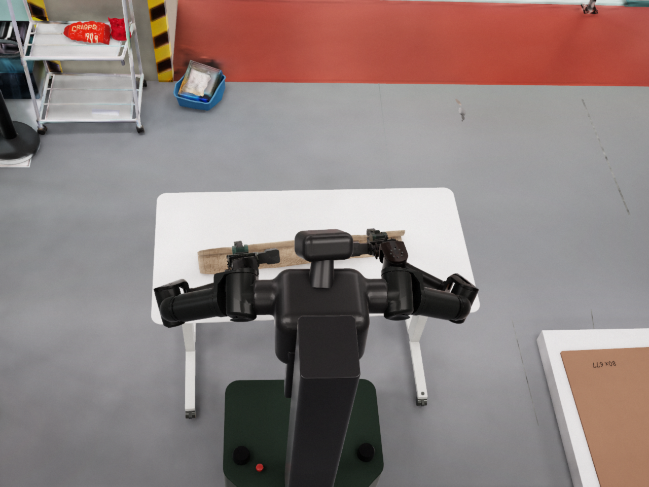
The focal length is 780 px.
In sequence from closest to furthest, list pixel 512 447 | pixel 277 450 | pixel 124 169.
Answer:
pixel 277 450 < pixel 512 447 < pixel 124 169

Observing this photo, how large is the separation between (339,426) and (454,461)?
134.3cm

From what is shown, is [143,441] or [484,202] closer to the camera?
[143,441]

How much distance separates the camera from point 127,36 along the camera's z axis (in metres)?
3.890

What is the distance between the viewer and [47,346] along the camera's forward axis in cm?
351.0

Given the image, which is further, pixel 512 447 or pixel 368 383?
pixel 512 447

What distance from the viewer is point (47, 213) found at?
395.8 cm

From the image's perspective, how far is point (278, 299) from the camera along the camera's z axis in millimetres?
2139

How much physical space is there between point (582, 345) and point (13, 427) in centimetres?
254.3

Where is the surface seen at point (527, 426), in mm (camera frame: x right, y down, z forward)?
(899, 811, 3438)

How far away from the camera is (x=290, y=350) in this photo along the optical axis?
2151 mm

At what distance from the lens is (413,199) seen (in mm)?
3138

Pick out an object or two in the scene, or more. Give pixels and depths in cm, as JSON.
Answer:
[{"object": "clear square container", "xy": [203, 69], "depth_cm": 446.2}, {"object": "blue bin", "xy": [208, 105], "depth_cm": 442.2}, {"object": "rack", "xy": [91, 101], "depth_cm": 433.9}, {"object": "snack bag", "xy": [97, 33], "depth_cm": 403.1}]

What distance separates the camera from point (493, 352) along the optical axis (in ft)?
11.981

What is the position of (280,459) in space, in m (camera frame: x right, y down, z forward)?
(-0.165, 0.816, 2.930)

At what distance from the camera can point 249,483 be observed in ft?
9.415

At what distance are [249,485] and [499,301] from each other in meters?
1.609

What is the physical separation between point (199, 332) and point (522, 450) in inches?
60.58
